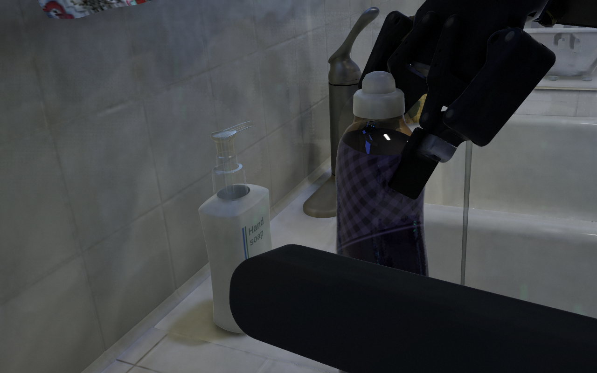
measured depth of point <411, 183>: 13 inches
distance from camera to point <412, 203>: 14 inches
point <384, 166> depth from viewpoint: 13 inches
